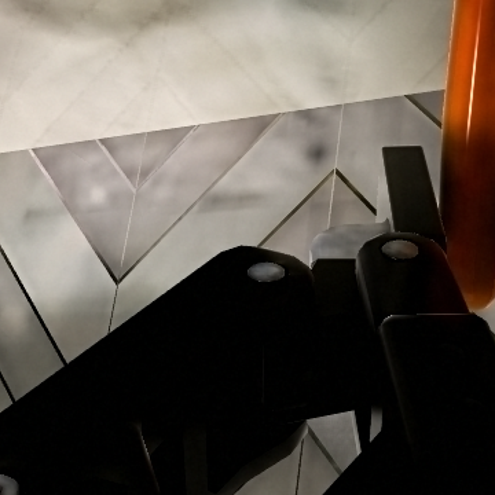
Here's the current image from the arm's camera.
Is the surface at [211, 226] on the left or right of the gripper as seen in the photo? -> left
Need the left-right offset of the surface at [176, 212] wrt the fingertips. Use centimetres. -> left 10.5
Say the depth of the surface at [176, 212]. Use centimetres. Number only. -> 60.6
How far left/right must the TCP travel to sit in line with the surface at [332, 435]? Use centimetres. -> left 0.8
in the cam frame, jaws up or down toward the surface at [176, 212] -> down
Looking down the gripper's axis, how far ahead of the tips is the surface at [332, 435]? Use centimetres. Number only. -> 23.6
